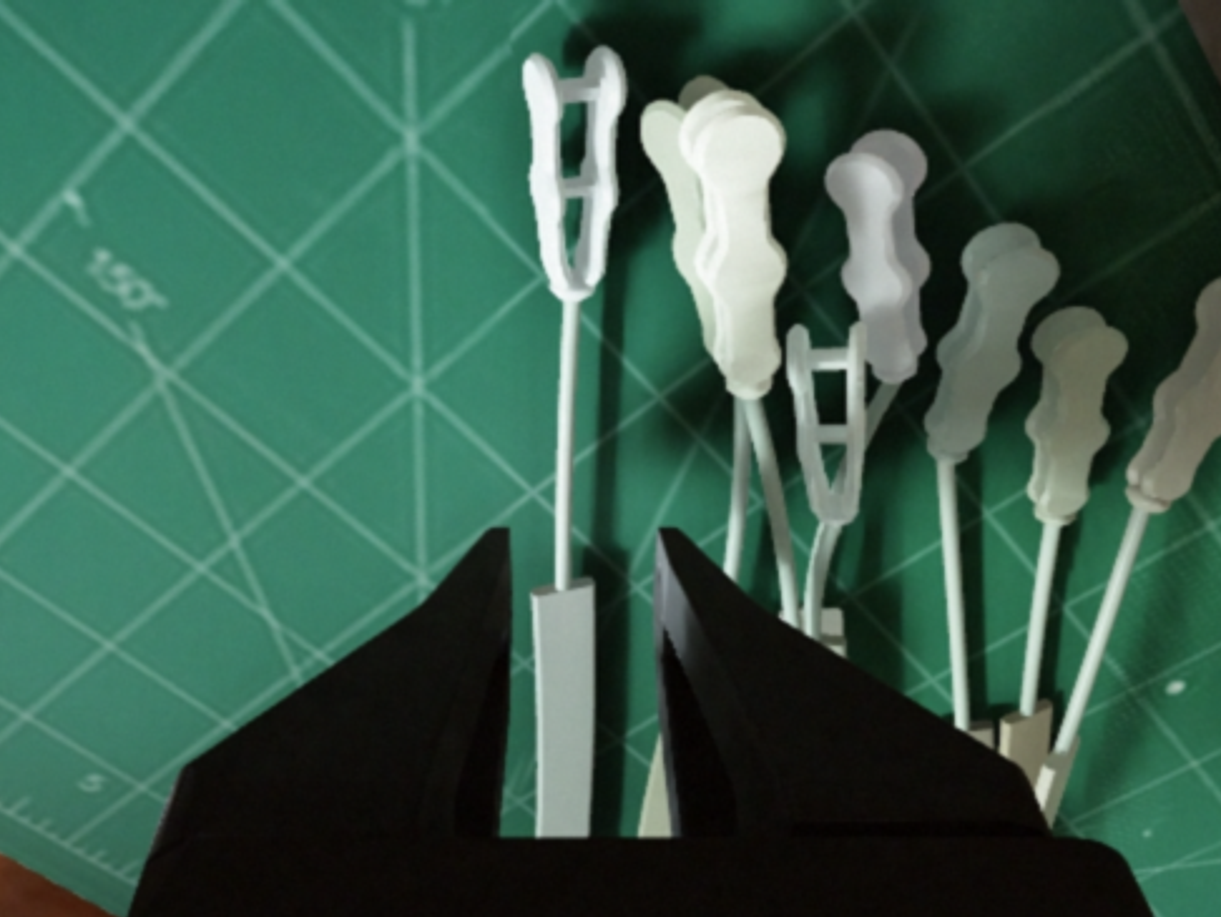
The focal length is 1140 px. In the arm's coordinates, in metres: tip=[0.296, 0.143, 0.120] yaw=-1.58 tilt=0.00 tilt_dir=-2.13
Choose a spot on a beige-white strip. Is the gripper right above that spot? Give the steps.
Beige-white strip: at (1204, 390)
Where the gripper would land: (580, 485)
Gap right in the image ≈ 0.084 m
Gap up in the image ≈ 0.022 m
Image right, in the arm's axes = (cos(yaw), sin(yaw)) = (cos(-1.58), sin(-1.58)) = (-0.009, -1.000)
Image up, in the arm's axes = (-sin(yaw), cos(yaw)) = (1.000, -0.009)
Move = gap right * image right + gap up * image up = 0.084 * (-0.009, -1.000) + 0.022 * (1.000, -0.009) = (0.021, -0.084) m
New position = tip + move = (0.296, 0.143) + (0.021, -0.084) = (0.317, 0.059) m
Distance to move = sqrt(0.021^2 + (-0.084)^2) = 0.087 m
Lined up (within 0.02 m)? 0.087 >= 0.02, so no
